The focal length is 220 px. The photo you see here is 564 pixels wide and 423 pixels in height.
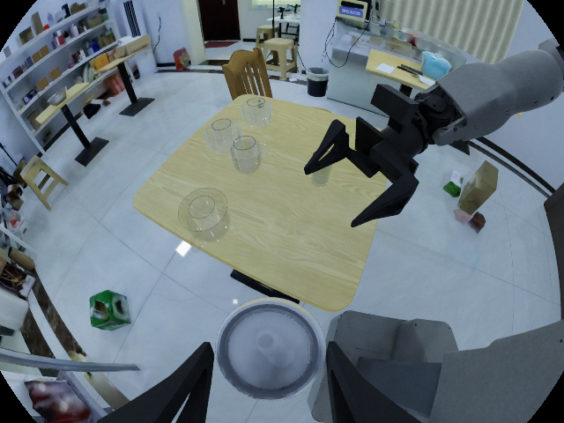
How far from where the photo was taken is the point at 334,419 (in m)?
0.07

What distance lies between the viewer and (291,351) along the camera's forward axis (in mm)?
103

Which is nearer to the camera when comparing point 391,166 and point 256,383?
point 256,383

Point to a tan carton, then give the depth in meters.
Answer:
[477, 187], 1.177 meters

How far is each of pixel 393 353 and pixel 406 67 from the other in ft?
5.29

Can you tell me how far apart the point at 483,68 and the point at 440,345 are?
859mm

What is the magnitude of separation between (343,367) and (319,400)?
0.88 metres

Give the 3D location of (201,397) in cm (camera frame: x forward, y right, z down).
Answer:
(7.9, -4.0, 9.3)

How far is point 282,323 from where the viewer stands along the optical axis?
0.11m

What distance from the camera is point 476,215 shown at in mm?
1307

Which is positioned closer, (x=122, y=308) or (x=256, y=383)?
(x=256, y=383)

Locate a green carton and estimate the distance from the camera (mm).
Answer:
(101,304), 917 mm

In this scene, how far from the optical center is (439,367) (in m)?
0.28

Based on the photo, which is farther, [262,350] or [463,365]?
[463,365]

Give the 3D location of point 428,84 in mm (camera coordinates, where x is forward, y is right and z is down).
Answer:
(961, 861, -747)

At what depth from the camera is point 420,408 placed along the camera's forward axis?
25.8 cm

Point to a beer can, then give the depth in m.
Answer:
(269, 336), 0.108 m

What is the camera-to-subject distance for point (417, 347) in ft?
1.97

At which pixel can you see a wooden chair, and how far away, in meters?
[242, 56], 0.959 meters

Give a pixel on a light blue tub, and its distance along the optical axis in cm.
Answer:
[435, 67], 96.9 cm

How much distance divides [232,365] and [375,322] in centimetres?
90.8

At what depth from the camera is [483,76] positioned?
0.627ft
